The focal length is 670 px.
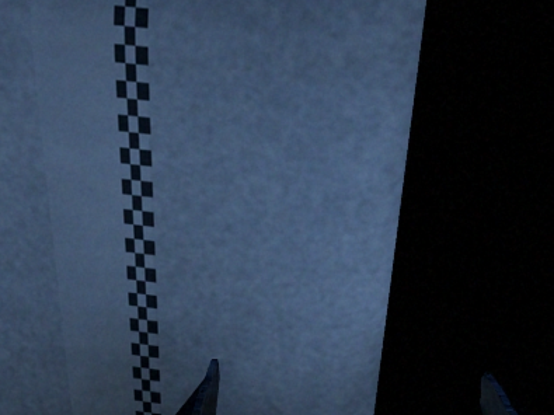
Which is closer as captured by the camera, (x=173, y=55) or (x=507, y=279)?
(x=173, y=55)

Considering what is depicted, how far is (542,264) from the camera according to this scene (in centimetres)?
18.3

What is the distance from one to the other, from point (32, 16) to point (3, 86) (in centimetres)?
1.9

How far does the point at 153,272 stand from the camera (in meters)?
0.181

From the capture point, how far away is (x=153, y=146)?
16.5cm

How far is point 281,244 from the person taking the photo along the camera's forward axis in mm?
171

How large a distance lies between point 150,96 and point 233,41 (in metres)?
0.024

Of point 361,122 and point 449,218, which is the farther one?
point 449,218

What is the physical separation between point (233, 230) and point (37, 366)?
7.8 centimetres

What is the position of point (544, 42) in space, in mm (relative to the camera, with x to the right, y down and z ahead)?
(65, -40, 158)

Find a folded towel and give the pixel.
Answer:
(176, 126)

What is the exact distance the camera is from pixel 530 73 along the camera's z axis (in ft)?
0.531

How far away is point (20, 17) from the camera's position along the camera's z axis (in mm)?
158

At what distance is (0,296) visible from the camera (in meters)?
0.193

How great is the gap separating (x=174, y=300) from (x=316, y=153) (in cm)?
5.9

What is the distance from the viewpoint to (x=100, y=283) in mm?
186

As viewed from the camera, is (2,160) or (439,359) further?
(439,359)

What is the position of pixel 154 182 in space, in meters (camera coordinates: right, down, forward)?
(-0.031, -0.006, 0.170)
